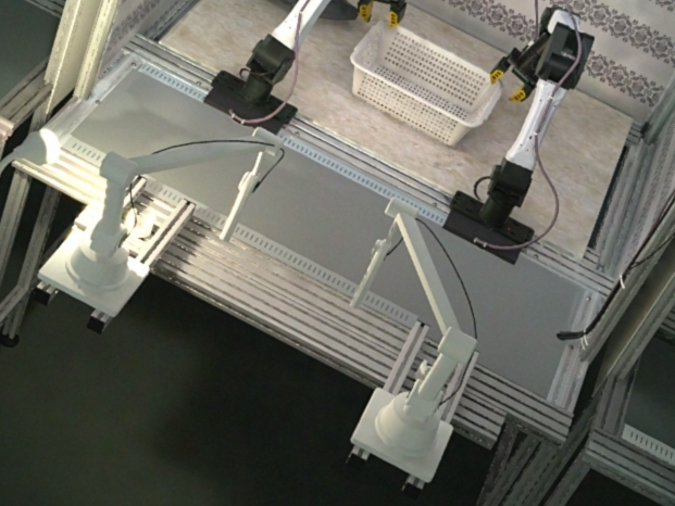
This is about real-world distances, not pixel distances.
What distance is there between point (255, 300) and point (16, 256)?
1.206 metres

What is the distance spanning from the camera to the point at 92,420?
375.5 cm

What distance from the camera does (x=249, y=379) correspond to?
404.3cm

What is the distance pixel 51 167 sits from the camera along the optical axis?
10.379ft

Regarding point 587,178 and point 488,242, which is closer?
point 488,242

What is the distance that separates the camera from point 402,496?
3.927 metres

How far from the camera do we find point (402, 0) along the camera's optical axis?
3759 millimetres

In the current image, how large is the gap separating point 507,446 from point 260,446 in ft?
2.027

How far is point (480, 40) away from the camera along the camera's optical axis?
4185mm

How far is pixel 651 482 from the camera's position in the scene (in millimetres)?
3104

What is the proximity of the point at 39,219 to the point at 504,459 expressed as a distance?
1.277 meters

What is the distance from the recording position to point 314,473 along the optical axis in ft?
12.728

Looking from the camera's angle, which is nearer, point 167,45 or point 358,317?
point 358,317

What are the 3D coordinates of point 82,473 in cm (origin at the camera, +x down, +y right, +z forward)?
(51.4, -59.3, 362.5)

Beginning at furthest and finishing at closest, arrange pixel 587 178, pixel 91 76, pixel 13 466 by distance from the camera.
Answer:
1. pixel 587 178
2. pixel 13 466
3. pixel 91 76

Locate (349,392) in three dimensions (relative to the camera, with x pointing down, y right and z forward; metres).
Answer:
(0.370, 0.032, 4.137)

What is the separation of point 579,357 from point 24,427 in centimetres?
131.3
